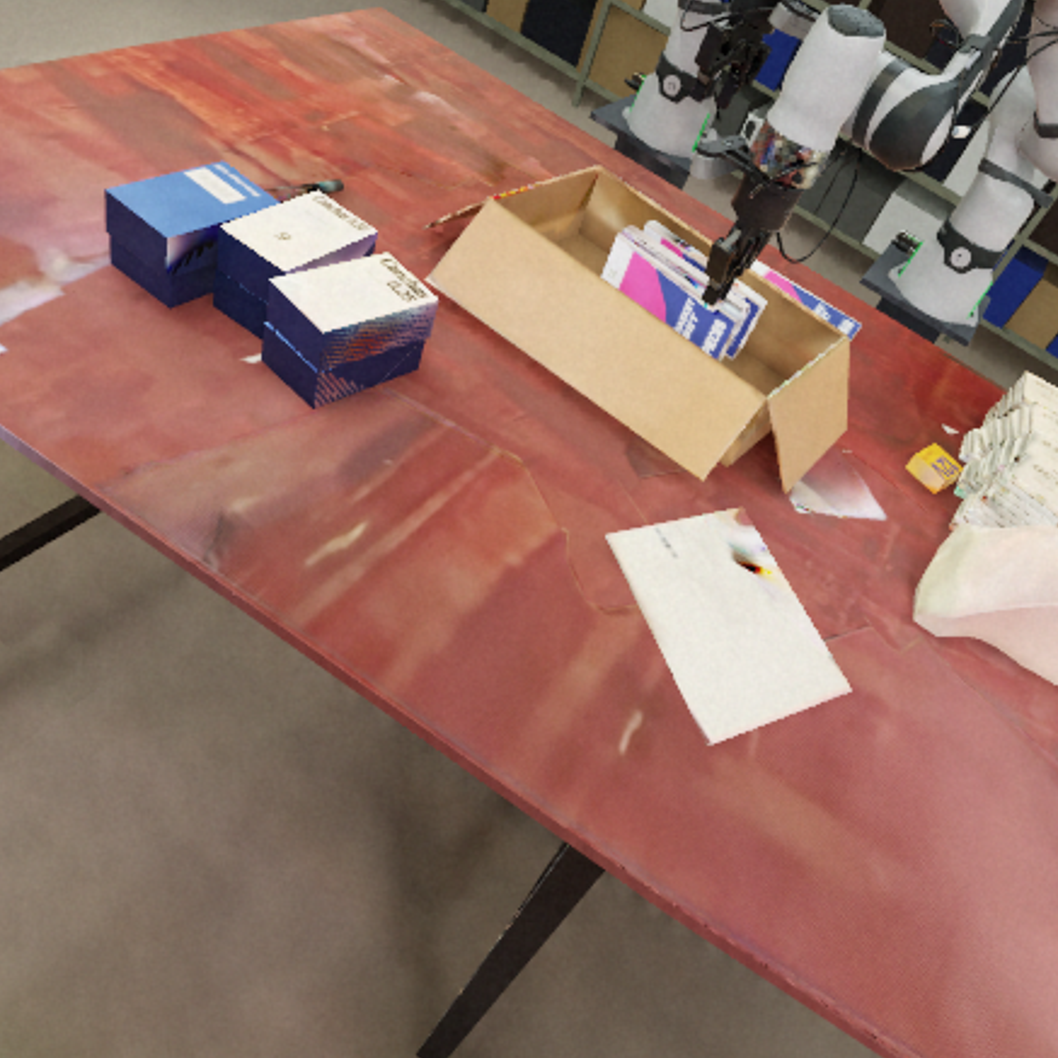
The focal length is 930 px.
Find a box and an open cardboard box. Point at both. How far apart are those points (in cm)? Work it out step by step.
Box: at (267, 253), depth ≈ 100.0 cm
Open cardboard box: at (572, 228), depth ≈ 144.6 cm
Gap across the image ≈ 37.6 cm
Depth gap = 144.6 - 100.0 = 44.6 cm
Straight-line distance = √(gap across the image² + depth gap²) = √(37.6² + 44.6²) = 58.3 cm
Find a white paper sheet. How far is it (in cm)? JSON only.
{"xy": [739, 681], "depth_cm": 97.1}
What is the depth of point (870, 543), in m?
1.204
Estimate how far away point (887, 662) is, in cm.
106.8
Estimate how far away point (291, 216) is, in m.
1.058
